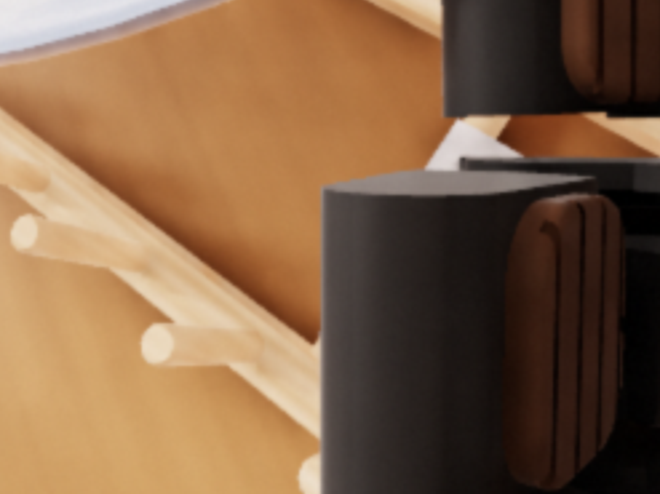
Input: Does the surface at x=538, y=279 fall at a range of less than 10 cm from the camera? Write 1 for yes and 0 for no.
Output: 1
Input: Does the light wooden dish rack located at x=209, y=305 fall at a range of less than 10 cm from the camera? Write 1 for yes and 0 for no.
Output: 0
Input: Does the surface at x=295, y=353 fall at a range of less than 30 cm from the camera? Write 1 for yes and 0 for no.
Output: 1
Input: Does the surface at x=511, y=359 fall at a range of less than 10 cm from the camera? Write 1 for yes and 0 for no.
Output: 1
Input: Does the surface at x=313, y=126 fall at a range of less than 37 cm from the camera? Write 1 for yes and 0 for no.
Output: 1
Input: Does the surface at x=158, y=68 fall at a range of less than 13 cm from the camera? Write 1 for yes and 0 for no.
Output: 0
